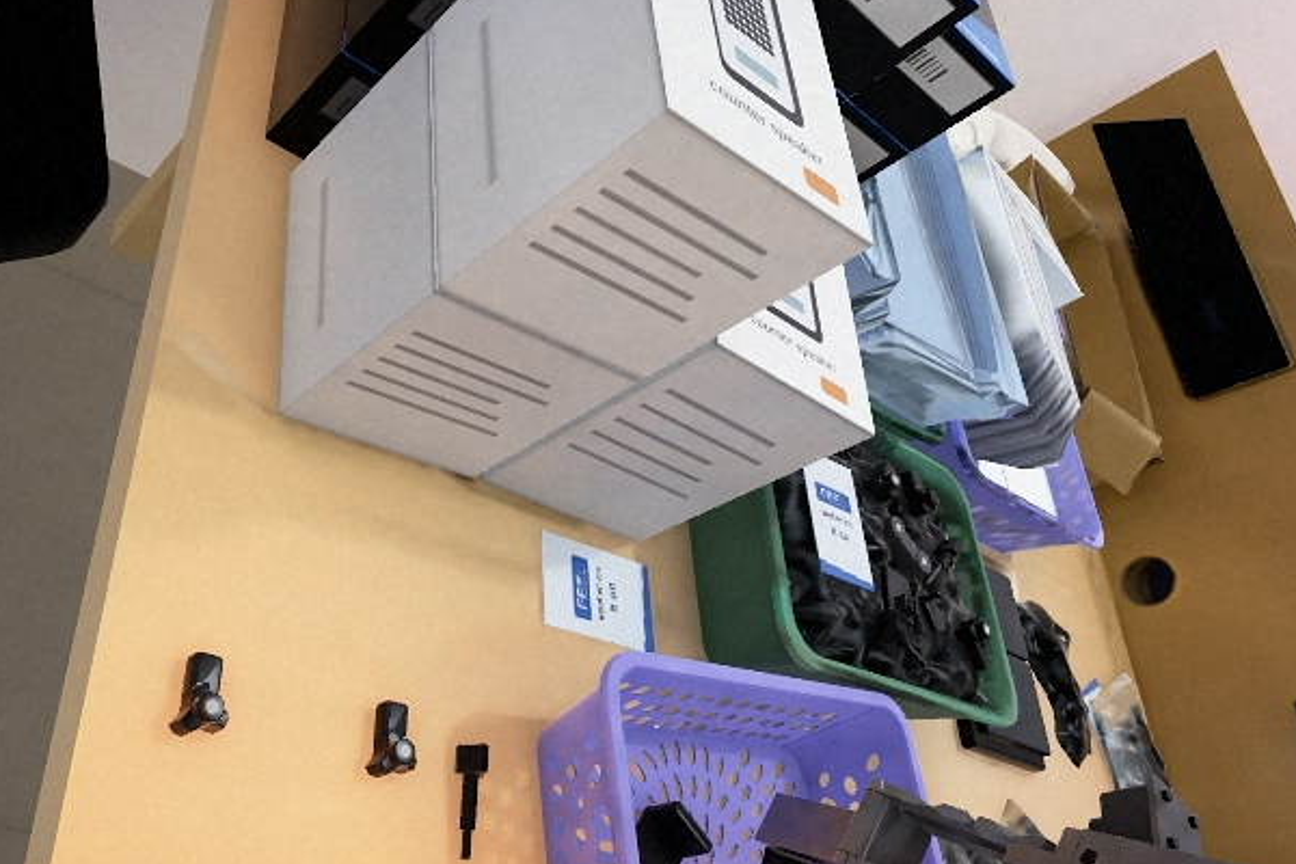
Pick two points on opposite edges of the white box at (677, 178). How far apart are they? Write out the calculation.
Actual size ≈ 15.4 cm
Edges: (434, 185), (855, 174)
Size in the image = √((855 − 434)² + (185 − 174)²) = 421 px
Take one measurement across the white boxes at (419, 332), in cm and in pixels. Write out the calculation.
Actual size ≈ 16.9 cm
Edges: (311, 152), (497, 462)
Size in the image = √((497 − 311)² + (462 − 152)²) = 362 px
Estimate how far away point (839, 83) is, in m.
0.507
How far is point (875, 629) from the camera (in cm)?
61.3
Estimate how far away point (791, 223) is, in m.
0.382
